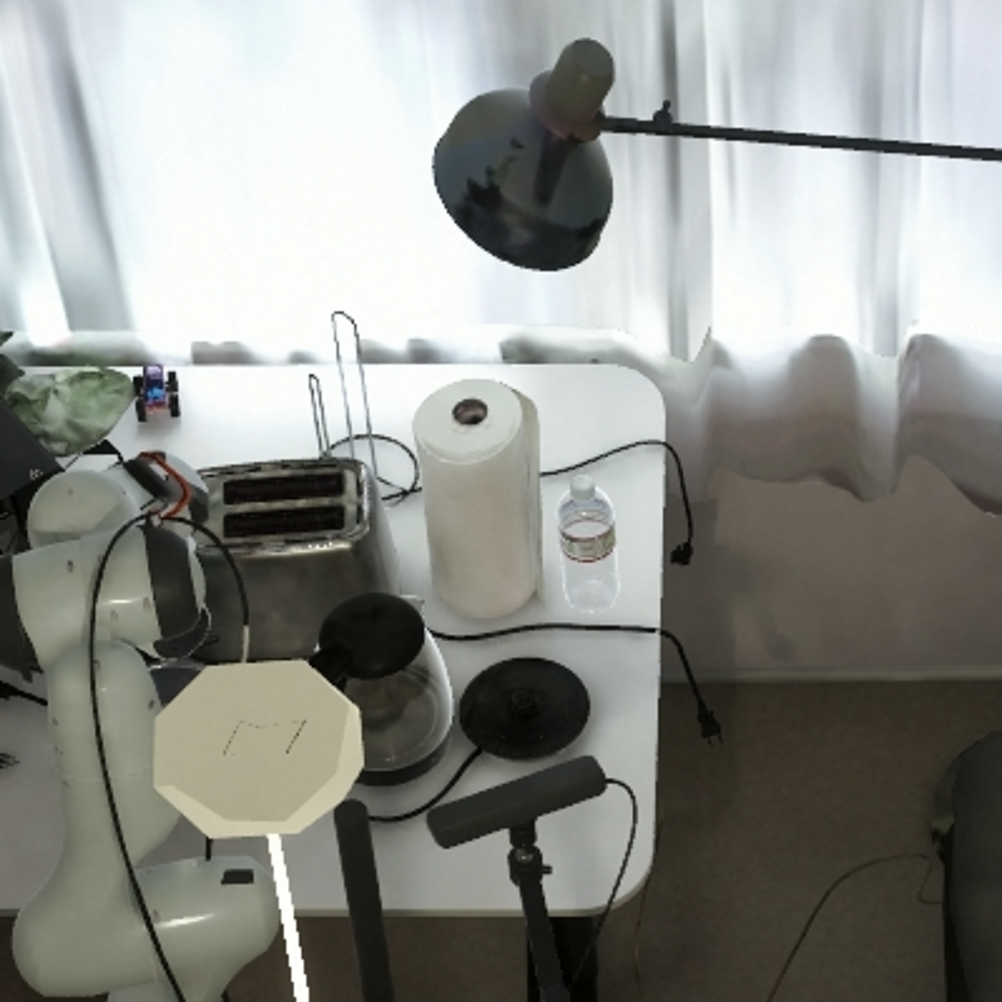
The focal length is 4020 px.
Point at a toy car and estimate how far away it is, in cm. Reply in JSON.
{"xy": [156, 398], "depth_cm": 476.5}
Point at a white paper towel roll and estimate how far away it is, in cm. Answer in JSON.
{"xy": [458, 443], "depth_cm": 438.2}
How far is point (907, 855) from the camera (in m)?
5.227
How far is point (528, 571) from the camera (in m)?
4.556
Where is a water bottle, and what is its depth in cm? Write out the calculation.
Location: (591, 518)
Opposite edges: (560, 553), (614, 548)
Size in the image = sqrt((614 - 560)^2 + (553 - 548)^2) = 54 px
Actual size ≈ 6.1 cm
Distance from the camera = focal length * actual size / size in the image = 4020 * 6.1 / 54 = 454.1 cm
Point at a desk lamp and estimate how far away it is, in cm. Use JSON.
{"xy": [546, 192], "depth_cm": 421.7}
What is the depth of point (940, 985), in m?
5.096
